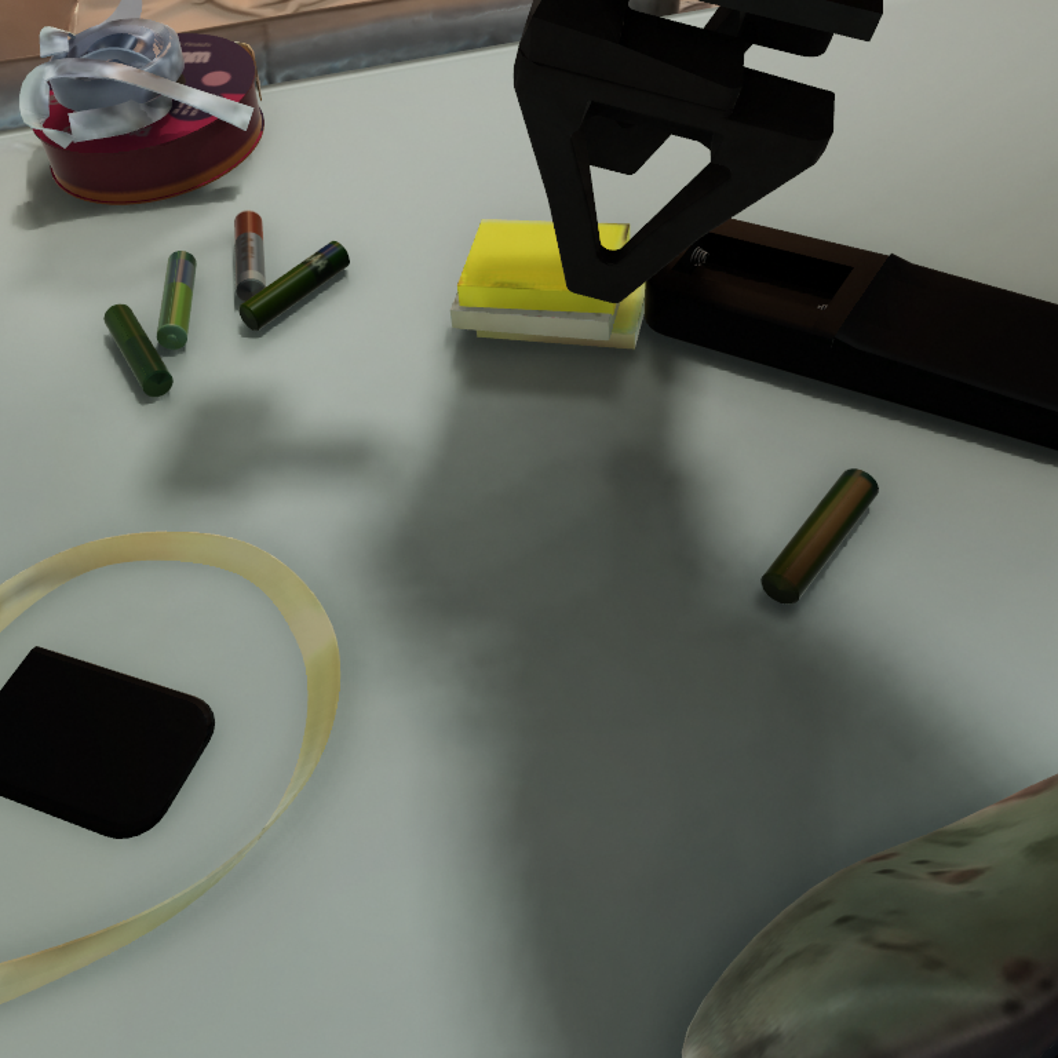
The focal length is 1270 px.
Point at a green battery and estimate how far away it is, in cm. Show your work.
Location: (317, 269)
Edge pixels: (243, 321), (345, 249)
Apparent size = √((345 - 243)² + (321 - 249)²) = 125 px
Actual size ≈ 4.4 cm
Distance from the camera = focal length × actual size / apparent size = 1270 × 4.4 / 125 = 44.7 cm
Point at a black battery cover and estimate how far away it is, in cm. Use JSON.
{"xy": [24, 741], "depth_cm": 32.2}
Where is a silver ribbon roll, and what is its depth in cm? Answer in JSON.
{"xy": [104, 87], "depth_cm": 46.5}
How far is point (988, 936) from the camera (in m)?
0.203
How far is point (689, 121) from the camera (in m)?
0.264
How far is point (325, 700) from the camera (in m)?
0.313
